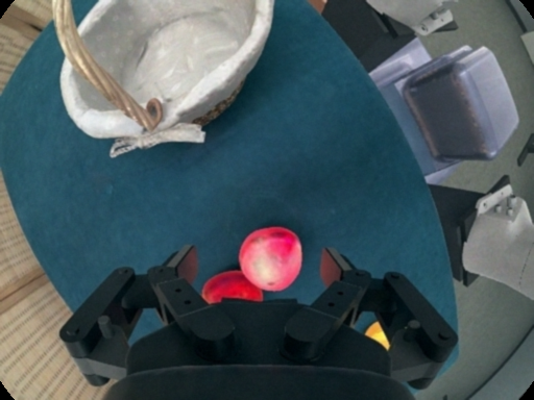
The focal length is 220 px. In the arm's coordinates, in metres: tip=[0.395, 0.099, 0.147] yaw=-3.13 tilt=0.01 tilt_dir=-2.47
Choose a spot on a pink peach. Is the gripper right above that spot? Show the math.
Pink peach: pixel (273, 260)
Where the gripper would land: (259, 214)
Gap right in the picture ≈ 0.016 m
Gap up in the picture ≈ -0.032 m
Picture right, in the arm's axes = (cos(yaw), sin(yaw)) = (cos(-3.13), sin(-3.13)) = (-1.000, -0.012)
Picture up, in the arm's axes = (-sin(yaw), cos(yaw)) = (0.012, -1.000)
Move = gap right × picture right + gap up × picture up = 0.016 × (-1.000, -0.012) + (-0.032) × (0.012, -1.000) = (-0.016, 0.032) m
Target = tip + move = (0.395, 0.099) + (-0.016, 0.032) = (0.379, 0.131) m
Distance to move = √((-0.016)² + 0.032²) = 0.036 m
Lined up (within 0.02 m)? 0.036 ≥ 0.02, so no
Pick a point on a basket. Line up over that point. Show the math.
Basket: pixel (159, 83)
Where the gripper would land: (259, 214)
Gap right in the picture ≈ -0.137 m
Gap up in the picture ≈ 0.173 m
Picture right, in the arm's axes = (cos(yaw), sin(yaw)) = (cos(-3.13), sin(-3.13)) = (-1.000, -0.012)
Picture up, in the arm's axes = (-sin(yaw), cos(yaw)) = (0.012, -1.000)
Move = gap right × picture right + gap up × picture up = -0.137 × (-1.000, -0.012) + 0.173 × (0.012, -1.000) = (0.139, -0.171) m
Target = tip + move = (0.395, 0.099) + (0.139, -0.171) = (0.534, -0.072) m
Distance to move = √(0.139² + (-0.171)²) = 0.220 m
Lined up before moving (within 0.02 m)? 0.220 ≥ 0.02, so no
